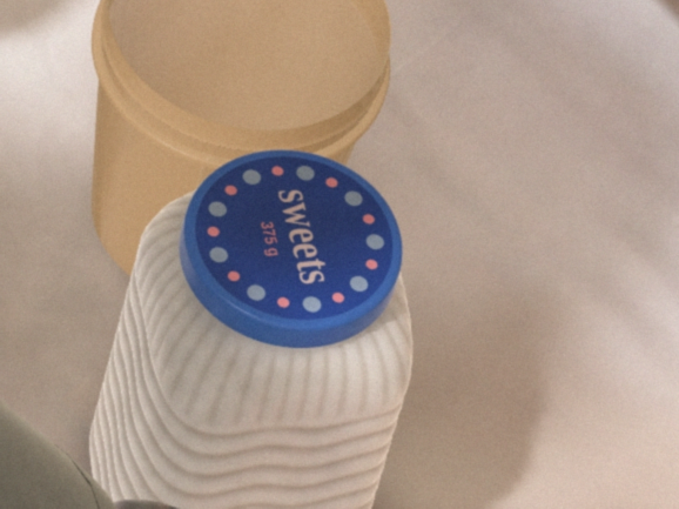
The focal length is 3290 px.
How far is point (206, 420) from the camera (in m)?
1.298
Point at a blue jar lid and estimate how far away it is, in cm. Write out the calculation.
Location: (281, 218)
Opposite edges: (185, 213), (396, 284)
Apparent size = sqrt((396 - 185)^2 + (284 - 213)^2) = 223 px
Physical size ≈ 8.7 cm
Depth = focal length * physical size / apparent size = 3290 * 8.7 / 223 = 128.4 cm
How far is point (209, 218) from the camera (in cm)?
129.1
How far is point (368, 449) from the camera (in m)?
1.344
